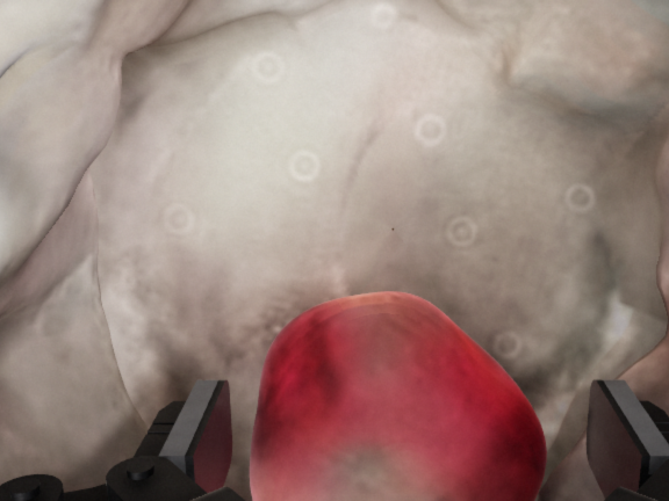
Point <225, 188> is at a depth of 9.0 inches.
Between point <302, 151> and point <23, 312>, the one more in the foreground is point <23, 312>.
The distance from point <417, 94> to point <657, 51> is 2.6 inches.
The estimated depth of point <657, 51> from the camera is 7.3 inches.
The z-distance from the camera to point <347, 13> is 8.4 inches.
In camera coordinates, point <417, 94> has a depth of 8.7 inches.
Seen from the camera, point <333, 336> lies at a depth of 7.3 inches.
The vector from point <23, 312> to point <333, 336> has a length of 2.7 inches.
